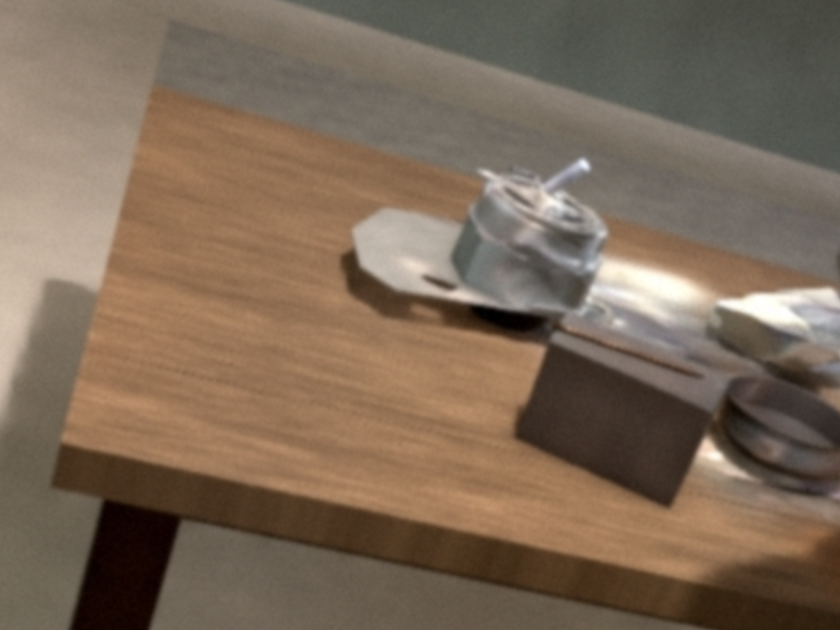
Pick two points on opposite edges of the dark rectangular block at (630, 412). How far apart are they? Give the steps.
Actual size ≈ 14.1 cm
Edges: (538, 371), (701, 444)
Apparent size = sqrt((701 - 538)^2 + (444 - 371)^2) = 179 px
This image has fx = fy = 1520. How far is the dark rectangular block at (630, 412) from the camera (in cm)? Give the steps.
Distance from the camera = focal length * actual size / apparent size = 1520 * 14.1 / 179 = 119.7 cm
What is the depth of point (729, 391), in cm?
134.6
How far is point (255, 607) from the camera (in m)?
2.247
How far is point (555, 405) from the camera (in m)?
1.213
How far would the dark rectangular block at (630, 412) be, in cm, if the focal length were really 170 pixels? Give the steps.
Distance from the camera = focal length * actual size / apparent size = 170 * 14.1 / 179 = 13.4 cm
